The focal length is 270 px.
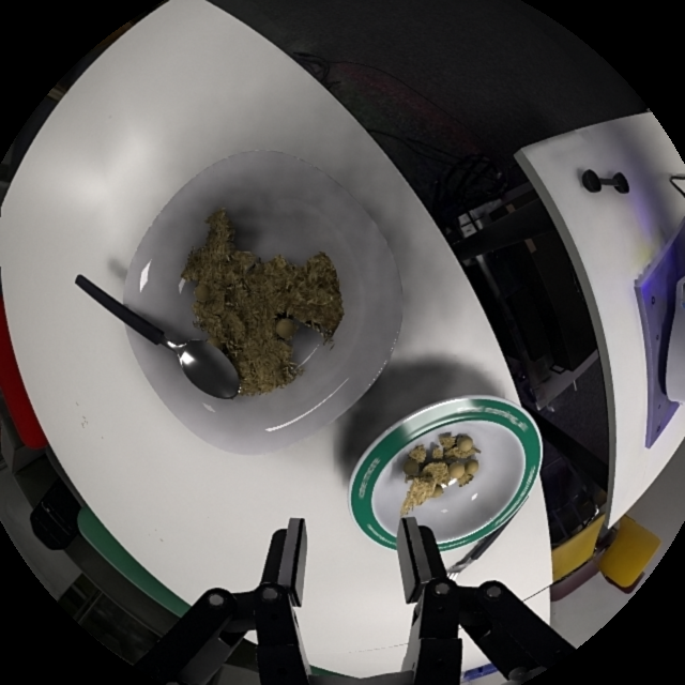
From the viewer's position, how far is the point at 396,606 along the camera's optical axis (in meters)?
0.27

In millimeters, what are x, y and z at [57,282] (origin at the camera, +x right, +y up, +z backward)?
(-414, 88, -217)

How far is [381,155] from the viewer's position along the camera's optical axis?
18.0cm

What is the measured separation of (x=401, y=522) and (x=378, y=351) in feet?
0.33

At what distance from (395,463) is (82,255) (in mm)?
430

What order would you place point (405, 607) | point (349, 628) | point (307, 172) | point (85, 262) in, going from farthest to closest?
point (349, 628)
point (405, 607)
point (85, 262)
point (307, 172)

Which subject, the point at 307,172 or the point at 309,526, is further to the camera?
the point at 309,526

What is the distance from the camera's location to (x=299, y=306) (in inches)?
7.52

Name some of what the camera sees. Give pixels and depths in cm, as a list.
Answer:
- white bowl [287, 207]: 17.4 cm
- yellow furniture [560, 549]: 56.1 cm
- rice [262, 335]: 19.8 cm
- black double-ended measuring spoon [594, 181]: 13.8 cm

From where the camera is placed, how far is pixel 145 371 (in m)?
0.18

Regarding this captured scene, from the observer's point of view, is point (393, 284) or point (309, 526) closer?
point (393, 284)

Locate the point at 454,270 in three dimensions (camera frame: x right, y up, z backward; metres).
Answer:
(0.088, 0.057, -0.192)

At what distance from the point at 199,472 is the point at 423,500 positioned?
230 mm

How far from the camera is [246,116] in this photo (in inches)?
6.98

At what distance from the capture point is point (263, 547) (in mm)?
254

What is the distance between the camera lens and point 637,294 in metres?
0.15

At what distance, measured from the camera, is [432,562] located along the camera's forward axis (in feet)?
0.24

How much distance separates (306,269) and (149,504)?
0.39m
